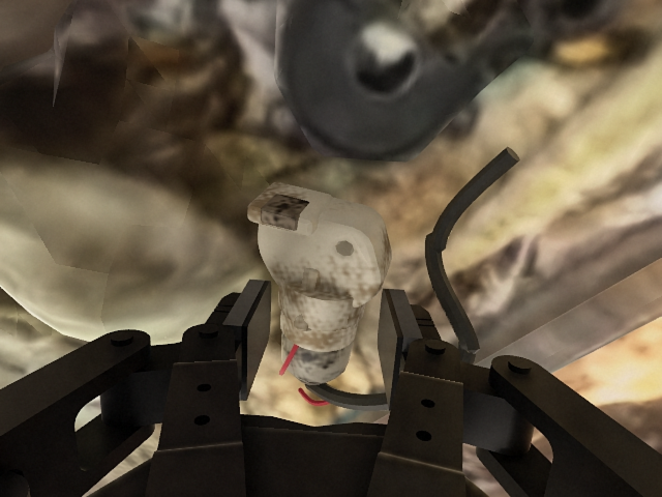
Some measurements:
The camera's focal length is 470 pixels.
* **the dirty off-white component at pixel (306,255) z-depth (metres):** 0.15
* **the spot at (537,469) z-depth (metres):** 0.10
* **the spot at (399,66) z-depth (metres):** 0.13
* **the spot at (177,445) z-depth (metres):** 0.07
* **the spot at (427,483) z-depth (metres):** 0.06
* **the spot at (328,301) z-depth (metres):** 0.15
